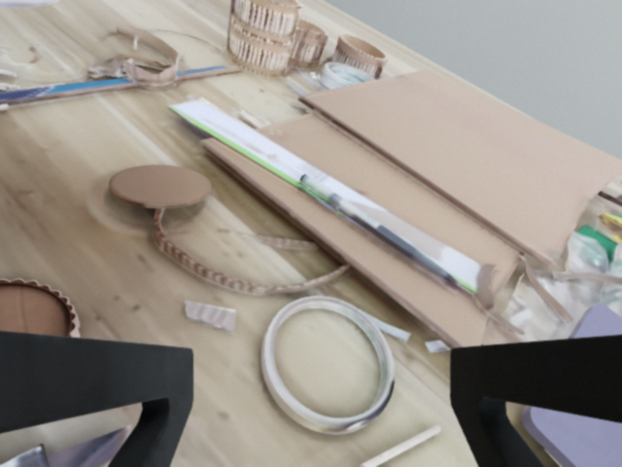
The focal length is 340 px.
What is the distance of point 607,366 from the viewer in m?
0.04

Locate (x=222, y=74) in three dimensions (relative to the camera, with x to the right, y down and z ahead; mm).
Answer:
(-123, -220, 477)

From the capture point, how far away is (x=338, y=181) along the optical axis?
1.114 feet

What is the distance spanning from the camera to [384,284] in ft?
0.85

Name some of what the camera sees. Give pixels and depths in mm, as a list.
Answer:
- brown corrugated strip [209, 275]: 240 mm
- dark pen [374, 227]: 288 mm
- white tape roll [269, 370]: 204 mm
- plain brown disc [186, 183]: 286 mm
- blue strip [73, 89]: 339 mm
- brown cardboard sheet [451, 227]: 342 mm

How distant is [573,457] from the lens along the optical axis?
8.20 inches

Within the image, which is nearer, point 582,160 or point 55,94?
point 55,94

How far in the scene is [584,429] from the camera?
0.22m

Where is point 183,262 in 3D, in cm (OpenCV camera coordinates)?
(-9.0, 2.0, 24.2)

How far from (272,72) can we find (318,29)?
0.17 m

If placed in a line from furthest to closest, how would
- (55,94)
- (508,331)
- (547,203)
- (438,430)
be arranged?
(547,203) → (55,94) → (508,331) → (438,430)

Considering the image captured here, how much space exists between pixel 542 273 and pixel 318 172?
25.9cm

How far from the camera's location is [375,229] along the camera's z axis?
28.8 cm

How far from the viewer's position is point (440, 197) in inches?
14.86

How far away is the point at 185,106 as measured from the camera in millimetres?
359

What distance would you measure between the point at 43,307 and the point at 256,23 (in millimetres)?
438

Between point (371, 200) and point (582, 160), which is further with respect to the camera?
point (582, 160)

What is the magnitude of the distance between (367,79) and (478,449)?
608 mm
